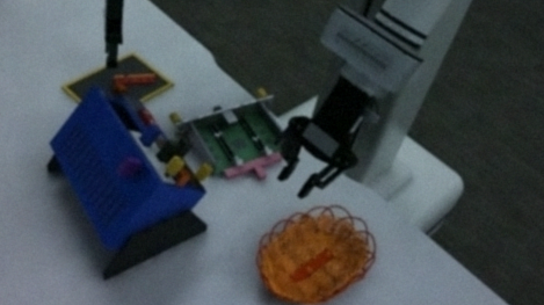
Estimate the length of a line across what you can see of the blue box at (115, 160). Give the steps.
True size ~ 23.1 cm
Endpoints: (83, 98), (163, 251)
Apparent size = sqrt((163 - 83)**2 + (251 - 98)**2) = 173 px
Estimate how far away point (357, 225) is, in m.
0.812
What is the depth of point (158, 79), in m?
0.982
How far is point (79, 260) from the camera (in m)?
0.712
